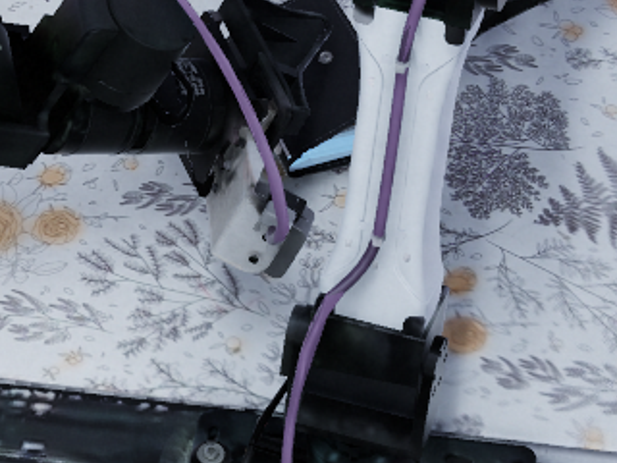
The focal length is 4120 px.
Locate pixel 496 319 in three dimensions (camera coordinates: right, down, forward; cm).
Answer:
(11.4, 5.3, 248.9)

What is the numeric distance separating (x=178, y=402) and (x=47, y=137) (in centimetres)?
20.3

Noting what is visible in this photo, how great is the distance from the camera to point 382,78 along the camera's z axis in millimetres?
2214

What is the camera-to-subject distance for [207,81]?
7.933 feet

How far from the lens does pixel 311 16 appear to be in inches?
98.51

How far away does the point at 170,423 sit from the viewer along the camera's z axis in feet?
8.03

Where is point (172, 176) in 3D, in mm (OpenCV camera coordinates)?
(-84, -34, 2553)

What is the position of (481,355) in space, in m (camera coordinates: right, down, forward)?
(0.104, 0.075, 2.474)

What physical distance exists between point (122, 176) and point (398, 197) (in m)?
0.35

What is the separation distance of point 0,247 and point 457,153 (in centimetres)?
29.0

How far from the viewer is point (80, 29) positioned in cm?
231.6

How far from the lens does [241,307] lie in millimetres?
2496

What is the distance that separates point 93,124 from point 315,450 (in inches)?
8.96

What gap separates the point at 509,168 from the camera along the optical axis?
255.4 cm

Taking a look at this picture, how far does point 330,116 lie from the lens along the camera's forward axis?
253.1 centimetres

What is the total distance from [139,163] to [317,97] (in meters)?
0.12

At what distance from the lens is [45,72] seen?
2.35 metres
